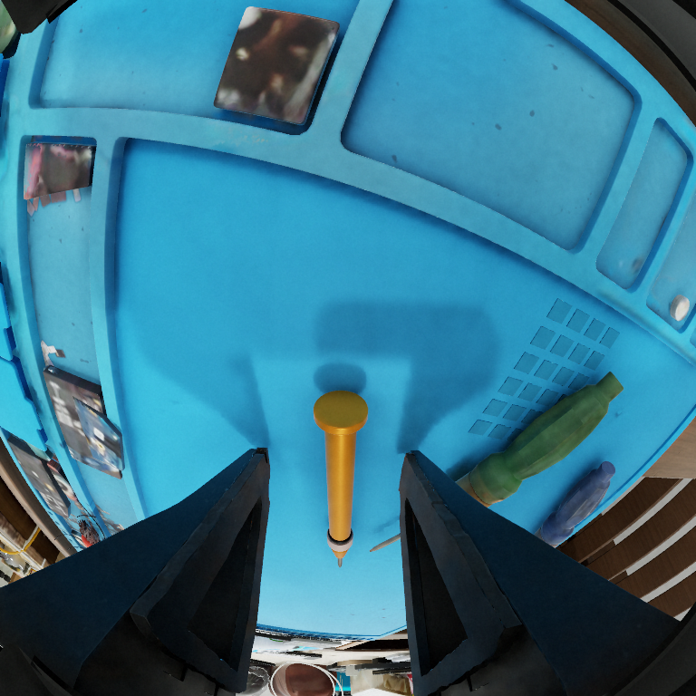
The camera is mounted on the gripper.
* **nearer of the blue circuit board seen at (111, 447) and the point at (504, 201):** The point at (504, 201)
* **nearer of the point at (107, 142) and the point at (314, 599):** The point at (107, 142)
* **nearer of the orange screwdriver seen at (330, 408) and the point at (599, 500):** The orange screwdriver seen at (330, 408)
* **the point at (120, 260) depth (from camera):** 6.7 centimeters
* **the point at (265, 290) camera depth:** 7.2 centimeters
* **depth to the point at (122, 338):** 7.8 centimeters
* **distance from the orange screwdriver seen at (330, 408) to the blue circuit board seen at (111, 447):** 8.1 centimeters
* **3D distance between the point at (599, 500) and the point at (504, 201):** 12.2 centimeters
